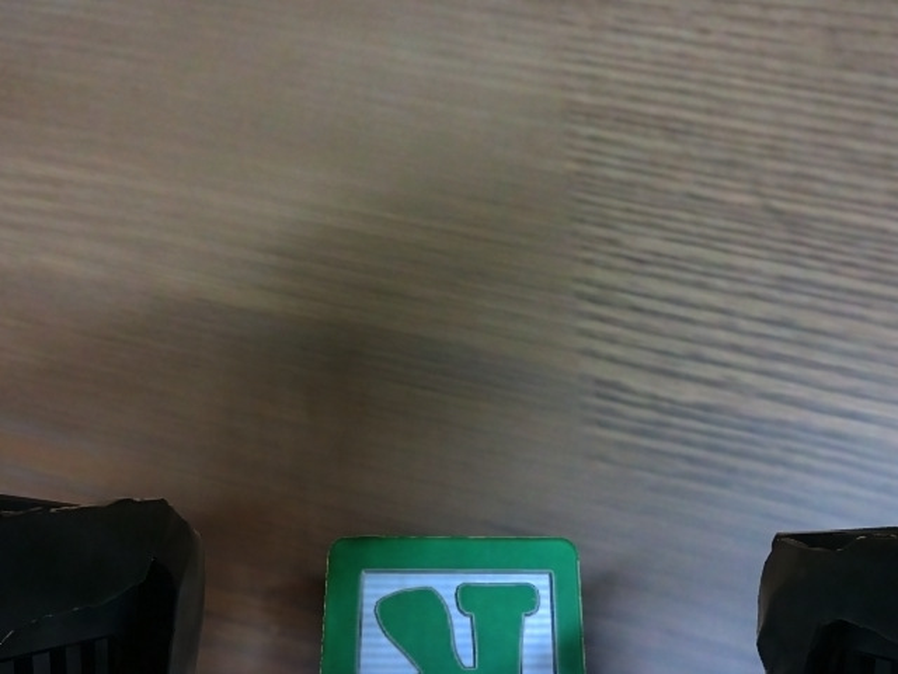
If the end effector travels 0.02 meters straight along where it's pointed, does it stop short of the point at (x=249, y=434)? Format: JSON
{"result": true}
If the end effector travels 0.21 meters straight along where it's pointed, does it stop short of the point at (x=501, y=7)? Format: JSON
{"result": false}
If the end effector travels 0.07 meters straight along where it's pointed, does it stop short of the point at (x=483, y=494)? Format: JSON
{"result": false}
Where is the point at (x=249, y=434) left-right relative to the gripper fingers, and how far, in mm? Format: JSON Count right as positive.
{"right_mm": -35}
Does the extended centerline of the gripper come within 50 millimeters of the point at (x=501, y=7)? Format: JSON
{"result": false}
